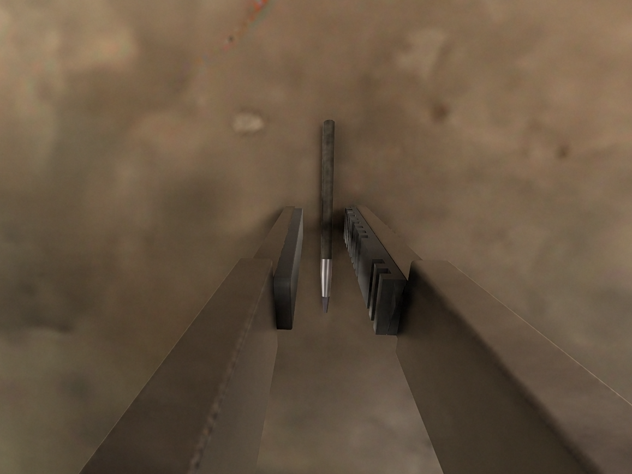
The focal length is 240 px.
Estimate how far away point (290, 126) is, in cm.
9.6
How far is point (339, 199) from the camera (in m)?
0.096
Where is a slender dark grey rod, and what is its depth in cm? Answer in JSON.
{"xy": [326, 242], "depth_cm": 9.3}
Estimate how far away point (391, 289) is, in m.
0.042
